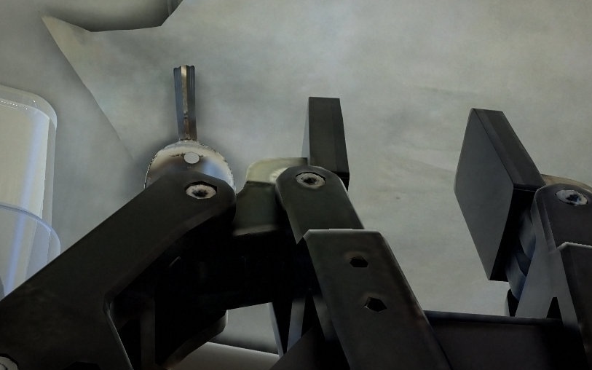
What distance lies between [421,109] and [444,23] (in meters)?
0.04

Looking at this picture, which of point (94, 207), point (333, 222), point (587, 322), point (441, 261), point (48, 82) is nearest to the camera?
point (587, 322)

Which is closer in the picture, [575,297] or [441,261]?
[575,297]

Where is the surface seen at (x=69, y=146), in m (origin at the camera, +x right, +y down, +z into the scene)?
(-0.085, -0.014, 0.279)

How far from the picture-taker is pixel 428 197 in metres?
0.30

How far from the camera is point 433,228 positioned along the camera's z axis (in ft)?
1.04

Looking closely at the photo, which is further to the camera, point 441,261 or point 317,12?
point 441,261

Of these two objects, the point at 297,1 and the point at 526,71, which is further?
the point at 526,71

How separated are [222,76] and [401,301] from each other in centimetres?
16.6

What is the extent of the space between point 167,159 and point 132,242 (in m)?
0.17

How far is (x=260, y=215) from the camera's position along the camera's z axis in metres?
0.13

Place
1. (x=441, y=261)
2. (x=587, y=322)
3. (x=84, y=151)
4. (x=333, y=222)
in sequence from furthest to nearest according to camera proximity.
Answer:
(x=441, y=261) > (x=84, y=151) > (x=333, y=222) > (x=587, y=322)

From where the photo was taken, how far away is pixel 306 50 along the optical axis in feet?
0.80

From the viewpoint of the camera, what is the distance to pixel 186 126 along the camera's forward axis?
0.843 ft

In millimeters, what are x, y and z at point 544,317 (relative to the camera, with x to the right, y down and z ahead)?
(36, 19, 111)

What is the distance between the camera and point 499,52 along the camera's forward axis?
0.827ft

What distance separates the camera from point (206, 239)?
119 mm

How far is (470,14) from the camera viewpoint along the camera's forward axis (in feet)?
0.79

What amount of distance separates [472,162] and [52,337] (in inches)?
4.09

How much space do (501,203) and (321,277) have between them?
6.0cm

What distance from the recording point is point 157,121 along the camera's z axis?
26.6cm

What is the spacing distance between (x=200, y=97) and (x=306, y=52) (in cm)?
4.0

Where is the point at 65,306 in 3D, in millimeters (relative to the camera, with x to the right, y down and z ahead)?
(-29, 15, 93)
